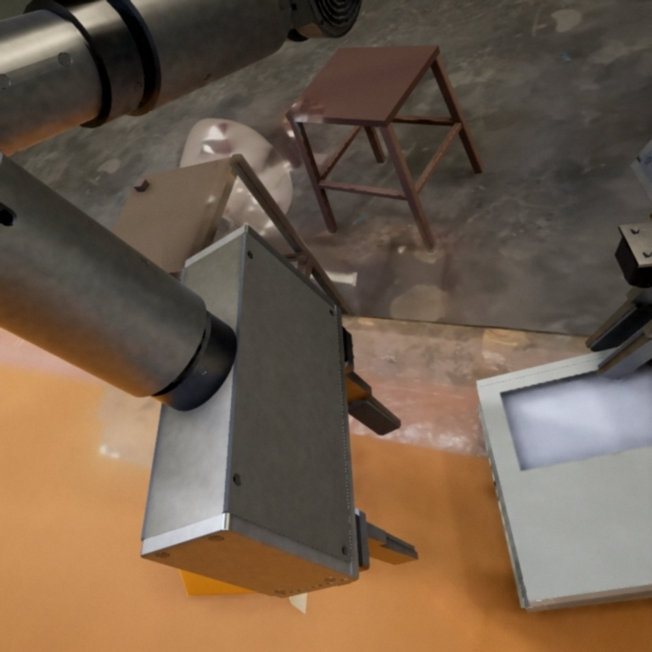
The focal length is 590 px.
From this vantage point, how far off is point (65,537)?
Its depth is about 20.9 inches.
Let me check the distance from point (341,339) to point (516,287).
It comes to 57.3 inches.
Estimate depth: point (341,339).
It's 13.0 inches away.
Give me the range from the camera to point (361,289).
Maybe 74.7 inches.
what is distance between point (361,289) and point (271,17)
Just about 62.7 inches.
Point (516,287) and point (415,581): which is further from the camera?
I'd go with point (516,287).
